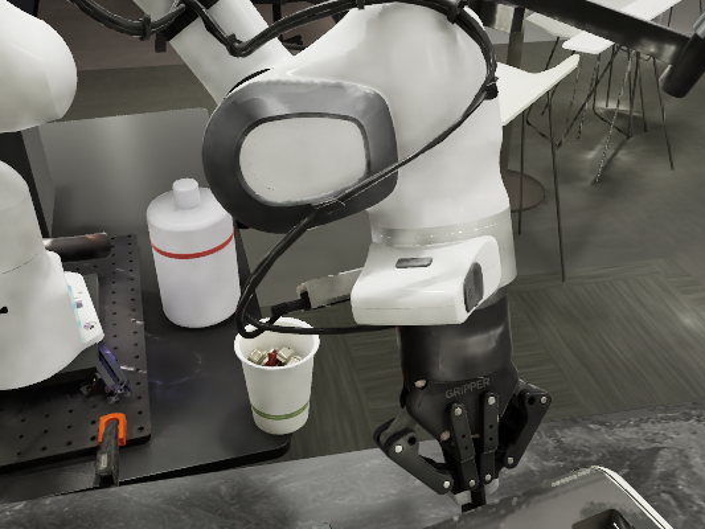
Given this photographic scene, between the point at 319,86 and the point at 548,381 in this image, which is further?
the point at 548,381

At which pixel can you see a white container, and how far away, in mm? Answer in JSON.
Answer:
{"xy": [189, 270], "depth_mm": 943}

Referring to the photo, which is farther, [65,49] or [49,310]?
[49,310]

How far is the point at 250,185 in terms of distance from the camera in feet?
1.34

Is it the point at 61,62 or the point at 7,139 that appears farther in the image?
the point at 7,139

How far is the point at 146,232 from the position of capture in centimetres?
120.7

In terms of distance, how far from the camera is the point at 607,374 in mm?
2220

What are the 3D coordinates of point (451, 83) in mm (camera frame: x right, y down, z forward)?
(55, -100, 404)

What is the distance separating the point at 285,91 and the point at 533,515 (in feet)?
0.92

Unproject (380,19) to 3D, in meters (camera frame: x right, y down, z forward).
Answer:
(0.015, -0.135, 0.402)

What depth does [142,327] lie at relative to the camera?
0.97 m

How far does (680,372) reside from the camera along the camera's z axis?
222.8cm

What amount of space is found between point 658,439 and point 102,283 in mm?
757

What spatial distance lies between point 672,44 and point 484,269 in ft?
0.98

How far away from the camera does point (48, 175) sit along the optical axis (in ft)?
4.16

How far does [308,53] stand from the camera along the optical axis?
1.370 feet

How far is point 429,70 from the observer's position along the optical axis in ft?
1.32

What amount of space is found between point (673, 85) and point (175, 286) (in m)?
0.64
